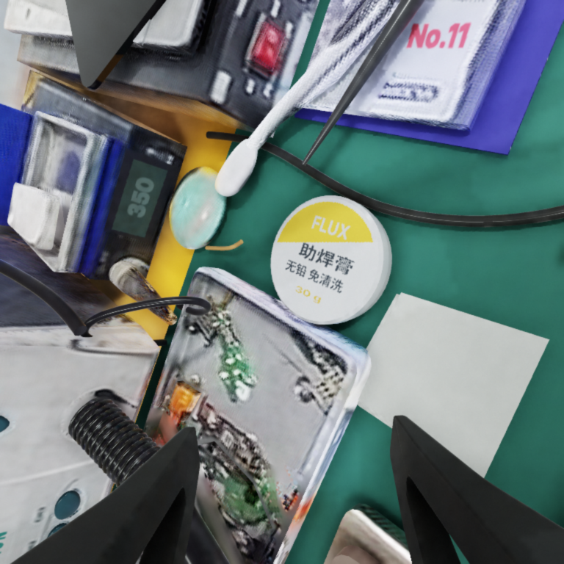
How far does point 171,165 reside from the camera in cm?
21.8

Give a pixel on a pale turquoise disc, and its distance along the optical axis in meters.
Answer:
[208,211], 0.191 meters

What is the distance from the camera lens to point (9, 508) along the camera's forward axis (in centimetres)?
16.4

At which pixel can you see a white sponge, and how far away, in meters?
(35, 226), 0.189 meters

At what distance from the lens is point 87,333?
0.574 feet

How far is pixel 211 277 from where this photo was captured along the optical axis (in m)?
0.198

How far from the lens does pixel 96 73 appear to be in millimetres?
176

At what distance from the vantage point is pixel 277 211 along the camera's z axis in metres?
0.178

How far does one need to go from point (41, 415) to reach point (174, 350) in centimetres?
6.3

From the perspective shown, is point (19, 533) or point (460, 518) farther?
point (19, 533)

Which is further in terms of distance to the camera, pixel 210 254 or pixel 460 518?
pixel 210 254

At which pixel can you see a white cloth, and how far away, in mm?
(422,380), 134 mm

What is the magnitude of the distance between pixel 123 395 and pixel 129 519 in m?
0.128

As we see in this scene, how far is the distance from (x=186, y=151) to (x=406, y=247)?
0.458 ft

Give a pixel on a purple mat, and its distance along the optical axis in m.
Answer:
[518, 74], 0.123 m

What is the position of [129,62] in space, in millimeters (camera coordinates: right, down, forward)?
(-72, -104, 187)

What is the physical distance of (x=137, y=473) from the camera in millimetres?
81

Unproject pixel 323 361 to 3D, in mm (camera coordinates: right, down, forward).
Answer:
(17, 32, 158)

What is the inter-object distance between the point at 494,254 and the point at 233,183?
10.8 cm

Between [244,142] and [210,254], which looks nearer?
[244,142]

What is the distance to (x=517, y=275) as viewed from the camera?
0.400 ft
